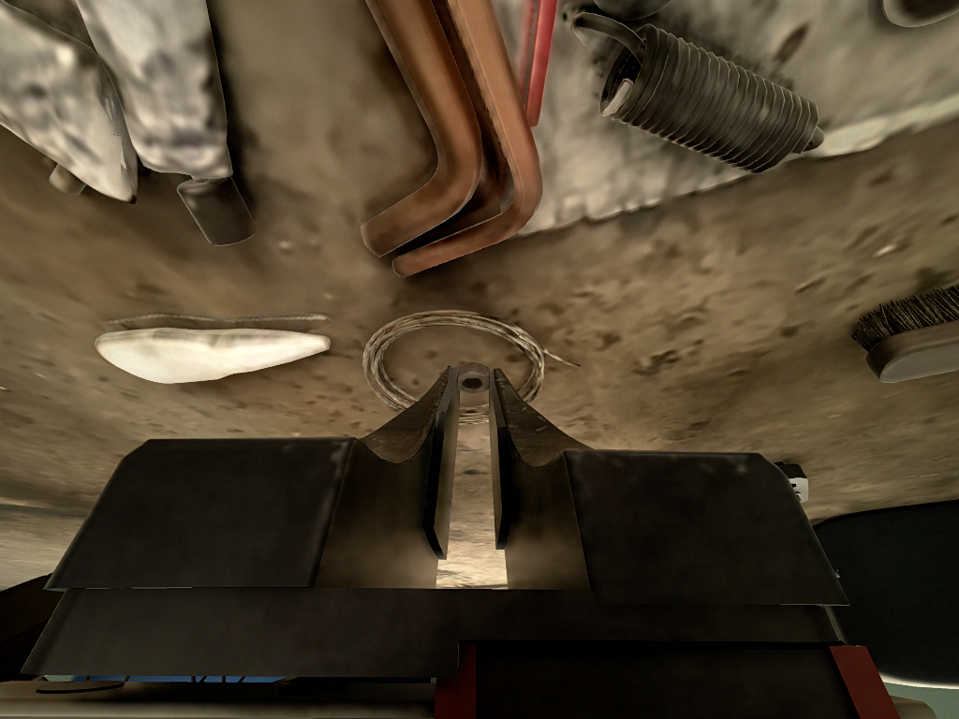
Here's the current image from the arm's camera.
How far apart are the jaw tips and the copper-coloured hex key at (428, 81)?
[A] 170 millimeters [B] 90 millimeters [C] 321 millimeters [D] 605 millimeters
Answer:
B
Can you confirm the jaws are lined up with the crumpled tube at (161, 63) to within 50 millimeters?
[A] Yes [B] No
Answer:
B
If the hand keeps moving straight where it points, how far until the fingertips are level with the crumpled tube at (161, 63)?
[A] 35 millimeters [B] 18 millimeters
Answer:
B
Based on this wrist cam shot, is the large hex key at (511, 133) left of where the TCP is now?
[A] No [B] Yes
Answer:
A
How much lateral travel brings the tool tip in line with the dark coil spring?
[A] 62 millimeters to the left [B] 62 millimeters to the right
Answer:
B
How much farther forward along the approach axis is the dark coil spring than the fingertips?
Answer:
7 millimeters
